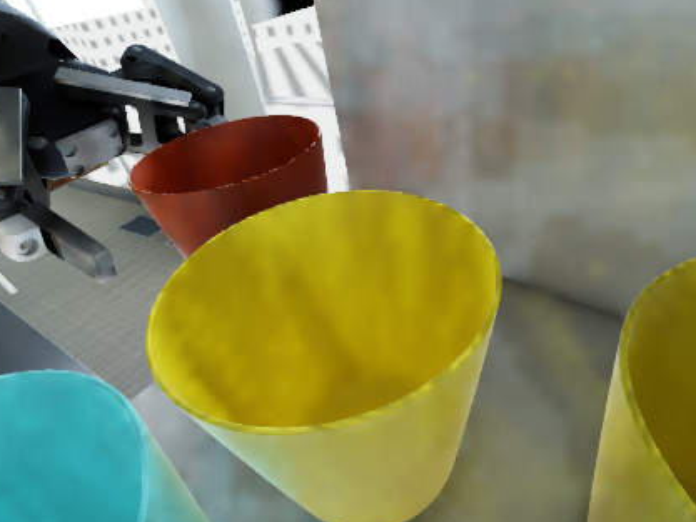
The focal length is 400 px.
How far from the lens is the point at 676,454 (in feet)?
0.341

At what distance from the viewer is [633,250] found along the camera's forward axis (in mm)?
147

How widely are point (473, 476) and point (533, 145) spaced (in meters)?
0.124

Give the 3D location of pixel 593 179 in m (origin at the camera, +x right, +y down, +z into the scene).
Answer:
(0.092, -0.030, 0.144)

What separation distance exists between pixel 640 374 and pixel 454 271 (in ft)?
0.162

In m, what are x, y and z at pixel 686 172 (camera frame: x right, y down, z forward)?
(0.110, -0.028, 0.123)

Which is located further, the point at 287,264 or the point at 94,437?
the point at 287,264

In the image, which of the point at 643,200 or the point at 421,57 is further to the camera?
the point at 421,57

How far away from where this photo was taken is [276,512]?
12.8cm

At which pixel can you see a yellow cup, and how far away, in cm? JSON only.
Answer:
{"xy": [374, 412], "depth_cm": 6.0}

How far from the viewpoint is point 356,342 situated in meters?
0.150

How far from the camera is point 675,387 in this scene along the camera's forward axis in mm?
91

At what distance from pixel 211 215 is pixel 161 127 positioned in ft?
0.425

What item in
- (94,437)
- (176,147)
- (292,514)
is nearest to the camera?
(94,437)

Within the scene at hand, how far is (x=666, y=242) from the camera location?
0.137 metres

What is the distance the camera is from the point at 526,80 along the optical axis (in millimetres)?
144

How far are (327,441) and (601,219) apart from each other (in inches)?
5.59

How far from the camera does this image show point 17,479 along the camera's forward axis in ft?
0.307
